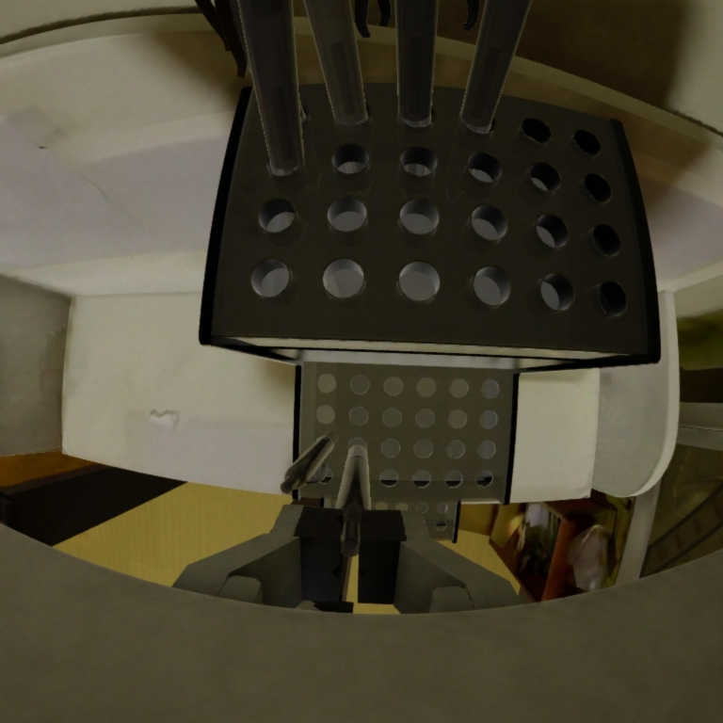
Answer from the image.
1. What depth would a depth sensor at the camera report for the translucent bag at x=589, y=571, in centimetres? Roughly is fine.
73 cm.
2. What depth would a depth sensor at the camera report for the transparent slender cylinder at x=278, y=24, in centimetres? Roughly is fine.
5 cm.
3. What depth would a depth sensor at the camera report for the spot at x=474, y=160, in centimetres? Roughly is fine.
10 cm.
